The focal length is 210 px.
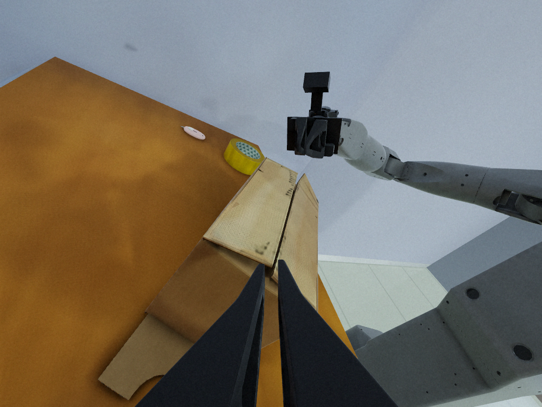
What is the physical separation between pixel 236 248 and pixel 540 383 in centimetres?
72.1

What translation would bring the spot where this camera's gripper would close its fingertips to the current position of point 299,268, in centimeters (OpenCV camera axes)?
(2.5, 2.1, 7.3)

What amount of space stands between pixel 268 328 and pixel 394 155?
2.515ft

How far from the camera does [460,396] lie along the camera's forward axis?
493 mm

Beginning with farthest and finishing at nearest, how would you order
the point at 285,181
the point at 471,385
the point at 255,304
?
1. the point at 471,385
2. the point at 285,181
3. the point at 255,304

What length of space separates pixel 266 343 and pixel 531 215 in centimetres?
77.5

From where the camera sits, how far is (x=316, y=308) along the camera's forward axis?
0.17m

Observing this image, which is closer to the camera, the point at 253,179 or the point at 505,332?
the point at 253,179

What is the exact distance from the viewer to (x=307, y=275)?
0.626 feet

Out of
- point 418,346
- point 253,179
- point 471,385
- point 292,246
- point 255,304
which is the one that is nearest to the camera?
point 255,304

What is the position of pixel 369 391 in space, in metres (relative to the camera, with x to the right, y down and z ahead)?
(0.019, 0.037, 0.042)

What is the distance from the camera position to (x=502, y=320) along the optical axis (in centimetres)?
44.4

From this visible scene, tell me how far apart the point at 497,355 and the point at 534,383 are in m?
0.09

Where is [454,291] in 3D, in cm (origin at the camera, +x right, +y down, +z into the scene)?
(46.2, 22.1, 53.0)

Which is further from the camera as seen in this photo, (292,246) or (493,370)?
(493,370)

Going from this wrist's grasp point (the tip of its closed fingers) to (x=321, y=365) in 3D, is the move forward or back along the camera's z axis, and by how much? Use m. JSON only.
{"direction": "back", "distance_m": 0.067}

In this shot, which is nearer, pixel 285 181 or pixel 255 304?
pixel 255 304

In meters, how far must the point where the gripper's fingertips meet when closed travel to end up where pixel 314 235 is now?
0.15

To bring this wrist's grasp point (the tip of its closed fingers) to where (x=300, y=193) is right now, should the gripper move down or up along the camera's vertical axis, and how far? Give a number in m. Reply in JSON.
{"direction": "up", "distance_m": 0.050}

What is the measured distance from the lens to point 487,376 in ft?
1.52

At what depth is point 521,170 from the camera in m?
0.57

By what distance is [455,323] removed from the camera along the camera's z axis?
53.5 centimetres

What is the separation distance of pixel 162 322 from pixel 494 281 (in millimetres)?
671

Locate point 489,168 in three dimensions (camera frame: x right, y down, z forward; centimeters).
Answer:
(63.7, -10.3, 61.5)

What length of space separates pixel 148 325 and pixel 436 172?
845 mm

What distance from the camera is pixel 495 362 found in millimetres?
440

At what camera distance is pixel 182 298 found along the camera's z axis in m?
0.19
